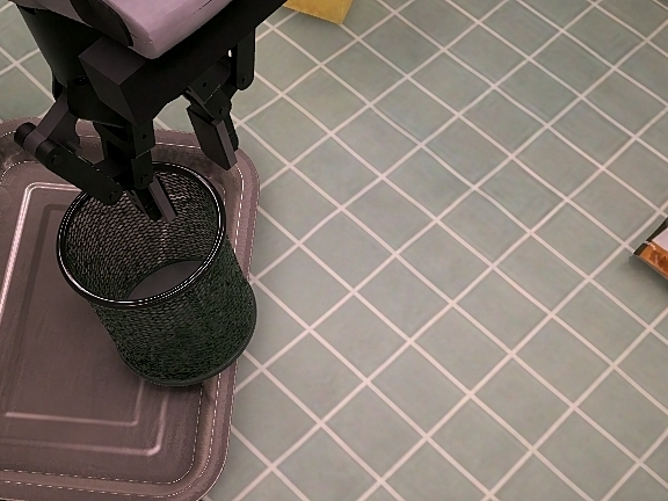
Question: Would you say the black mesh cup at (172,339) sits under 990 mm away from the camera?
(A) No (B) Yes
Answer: B

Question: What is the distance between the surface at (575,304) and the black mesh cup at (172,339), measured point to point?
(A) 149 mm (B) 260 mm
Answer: B

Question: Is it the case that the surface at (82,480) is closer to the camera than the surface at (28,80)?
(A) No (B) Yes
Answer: B

